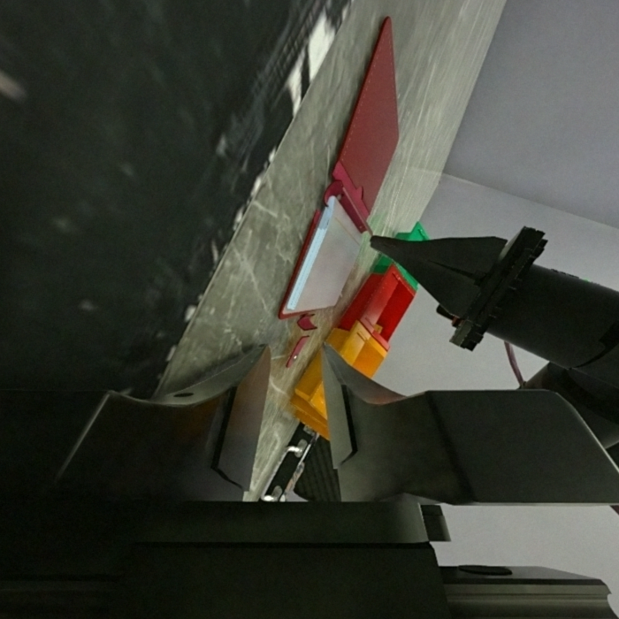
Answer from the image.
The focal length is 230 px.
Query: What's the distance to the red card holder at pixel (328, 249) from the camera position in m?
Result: 0.150 m
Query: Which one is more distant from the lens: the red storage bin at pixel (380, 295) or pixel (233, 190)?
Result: the red storage bin at pixel (380, 295)
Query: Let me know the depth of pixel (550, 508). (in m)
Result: 0.563 m
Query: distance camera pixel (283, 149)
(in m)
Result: 0.093 m
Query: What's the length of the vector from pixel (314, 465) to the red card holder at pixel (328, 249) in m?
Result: 0.675 m
